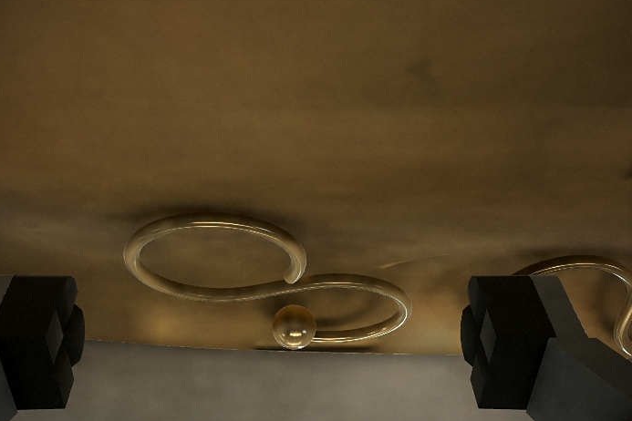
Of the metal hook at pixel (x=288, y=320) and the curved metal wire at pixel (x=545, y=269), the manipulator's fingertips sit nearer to the metal hook.
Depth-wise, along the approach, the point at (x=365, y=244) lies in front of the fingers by 18 millimeters.
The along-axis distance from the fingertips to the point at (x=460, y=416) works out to 12 millimeters.
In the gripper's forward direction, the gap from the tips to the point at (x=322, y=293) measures 32 millimeters.
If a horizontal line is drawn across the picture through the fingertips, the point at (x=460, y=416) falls below it.
